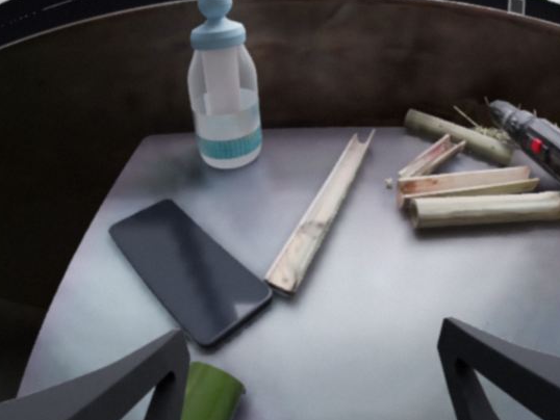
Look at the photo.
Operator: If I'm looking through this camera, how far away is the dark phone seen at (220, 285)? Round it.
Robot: 27 cm.
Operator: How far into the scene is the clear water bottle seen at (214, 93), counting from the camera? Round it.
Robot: 34 cm.
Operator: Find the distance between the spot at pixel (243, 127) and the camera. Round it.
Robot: 38 cm.
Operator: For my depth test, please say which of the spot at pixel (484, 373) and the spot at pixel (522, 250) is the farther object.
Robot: The spot at pixel (522, 250).
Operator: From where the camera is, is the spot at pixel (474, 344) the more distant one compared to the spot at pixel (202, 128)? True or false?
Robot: False.
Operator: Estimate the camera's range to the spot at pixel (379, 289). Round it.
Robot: 27 cm.
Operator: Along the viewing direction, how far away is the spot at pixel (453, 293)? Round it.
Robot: 26 cm.
